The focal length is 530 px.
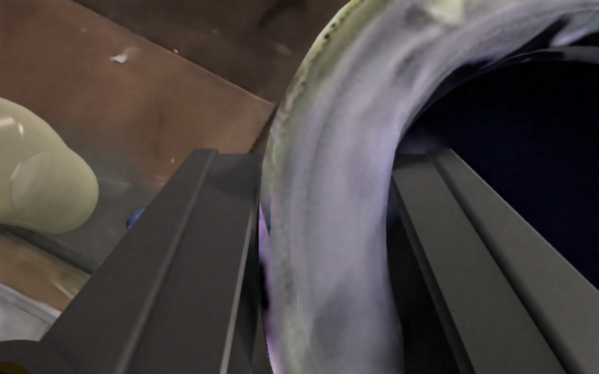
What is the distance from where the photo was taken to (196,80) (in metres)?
0.53

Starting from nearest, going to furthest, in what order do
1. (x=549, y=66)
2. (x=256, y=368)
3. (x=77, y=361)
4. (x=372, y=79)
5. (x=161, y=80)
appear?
(x=77, y=361), (x=372, y=79), (x=549, y=66), (x=256, y=368), (x=161, y=80)

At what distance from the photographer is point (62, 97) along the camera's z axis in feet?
1.68

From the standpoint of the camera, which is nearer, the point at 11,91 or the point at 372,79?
the point at 372,79

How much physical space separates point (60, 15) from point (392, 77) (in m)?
0.53

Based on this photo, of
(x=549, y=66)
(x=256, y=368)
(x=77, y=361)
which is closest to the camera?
(x=77, y=361)

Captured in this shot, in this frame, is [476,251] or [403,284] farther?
[403,284]

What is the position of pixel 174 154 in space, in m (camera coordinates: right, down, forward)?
(-0.121, -0.031, 0.511)

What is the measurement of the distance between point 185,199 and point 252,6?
20.13 inches

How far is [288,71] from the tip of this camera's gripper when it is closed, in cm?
46.0

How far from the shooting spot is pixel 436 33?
0.276 ft

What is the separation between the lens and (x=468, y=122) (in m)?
0.15

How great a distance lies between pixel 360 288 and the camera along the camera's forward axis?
0.07m

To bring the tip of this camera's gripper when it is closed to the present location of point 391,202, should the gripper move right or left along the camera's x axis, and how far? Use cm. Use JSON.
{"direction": "right", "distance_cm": 2.1}

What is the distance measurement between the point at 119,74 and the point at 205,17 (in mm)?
105

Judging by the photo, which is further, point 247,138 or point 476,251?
point 247,138

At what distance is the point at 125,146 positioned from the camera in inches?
20.05

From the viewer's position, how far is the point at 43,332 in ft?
1.56

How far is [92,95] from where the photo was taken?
1.689 ft

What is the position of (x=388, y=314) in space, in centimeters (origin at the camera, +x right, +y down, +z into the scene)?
(1.3, 1.8, 7.5)

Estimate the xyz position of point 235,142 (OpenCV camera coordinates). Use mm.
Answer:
(-62, -43, 517)

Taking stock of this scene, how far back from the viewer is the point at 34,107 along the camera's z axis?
0.51 meters

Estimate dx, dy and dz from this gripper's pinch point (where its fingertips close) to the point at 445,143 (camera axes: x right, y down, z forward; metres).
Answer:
(0.037, -0.017, 0.054)

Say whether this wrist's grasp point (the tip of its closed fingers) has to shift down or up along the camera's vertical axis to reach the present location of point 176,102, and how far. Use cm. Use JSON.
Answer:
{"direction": "up", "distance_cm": 8.8}

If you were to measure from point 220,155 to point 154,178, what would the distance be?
0.43 meters

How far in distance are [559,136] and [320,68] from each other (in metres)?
0.10
